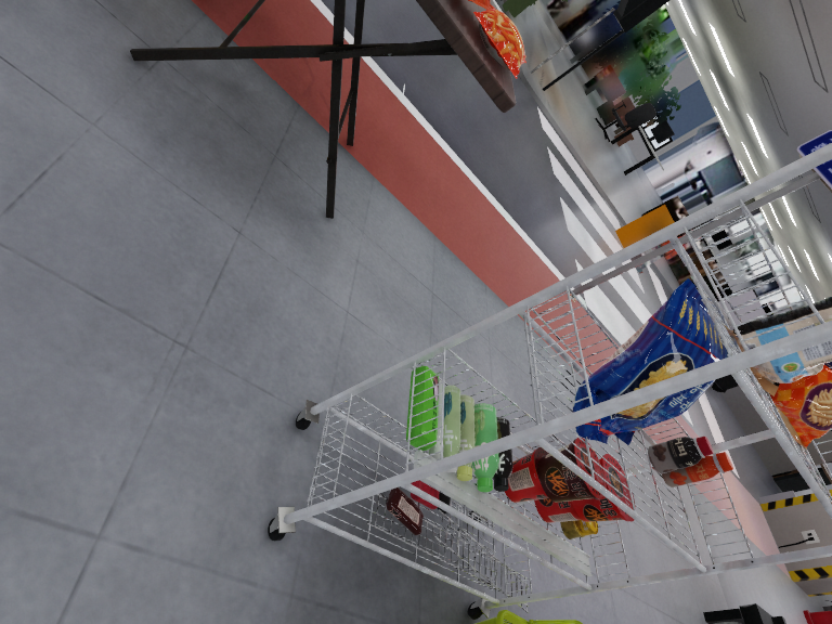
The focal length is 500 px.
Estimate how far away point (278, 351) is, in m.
1.266
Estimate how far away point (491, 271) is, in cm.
260.2
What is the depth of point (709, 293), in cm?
84.1
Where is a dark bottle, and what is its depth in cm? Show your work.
Pixel: (665, 452)
Edge pixels: (650, 462), (710, 444)
Size in pixels = sqrt((710 - 650)^2 + (462 - 444)^2) = 63 px
True size ≈ 12.6 cm
Distance = focal length * true size / size in pixels = 500 * 12.6 / 63 = 100.0 cm
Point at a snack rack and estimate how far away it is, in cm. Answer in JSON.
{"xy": [673, 386], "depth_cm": 61.5}
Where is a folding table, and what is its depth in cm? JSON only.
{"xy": [467, 38], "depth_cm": 113.7}
